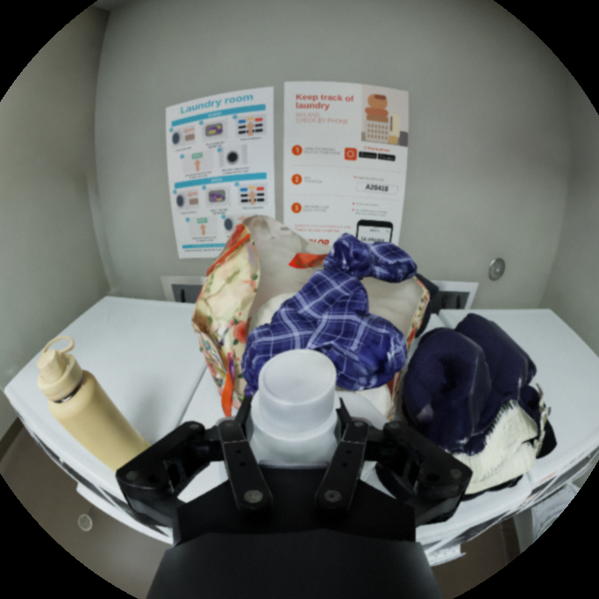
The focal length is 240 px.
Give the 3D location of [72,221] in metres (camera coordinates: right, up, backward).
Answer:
(-0.927, 0.304, -0.629)

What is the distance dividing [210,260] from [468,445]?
929 millimetres

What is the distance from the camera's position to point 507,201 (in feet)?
2.142

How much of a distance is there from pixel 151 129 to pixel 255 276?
0.784 meters

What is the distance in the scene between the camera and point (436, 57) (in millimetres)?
422

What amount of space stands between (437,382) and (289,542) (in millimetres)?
275

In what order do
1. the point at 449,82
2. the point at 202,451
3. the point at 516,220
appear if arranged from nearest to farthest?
the point at 202,451 → the point at 449,82 → the point at 516,220

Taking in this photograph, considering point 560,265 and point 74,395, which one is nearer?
point 74,395

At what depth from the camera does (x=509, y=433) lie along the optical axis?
230mm

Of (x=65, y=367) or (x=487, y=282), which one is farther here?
(x=487, y=282)

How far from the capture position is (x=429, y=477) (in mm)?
66

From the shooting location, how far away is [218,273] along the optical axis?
0.404 meters

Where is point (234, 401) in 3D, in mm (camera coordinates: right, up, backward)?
(-125, -199, -429)

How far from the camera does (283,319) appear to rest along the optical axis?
35.3 centimetres

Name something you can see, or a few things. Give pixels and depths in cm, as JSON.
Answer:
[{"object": "yellow water bottle", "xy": [98, 418], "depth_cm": 20.6}, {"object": "blue plaid clothing", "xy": [380, 348], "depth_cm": 29.2}]

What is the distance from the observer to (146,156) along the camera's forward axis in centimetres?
66.5

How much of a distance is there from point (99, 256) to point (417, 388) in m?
1.226

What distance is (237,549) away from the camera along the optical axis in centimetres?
2.7
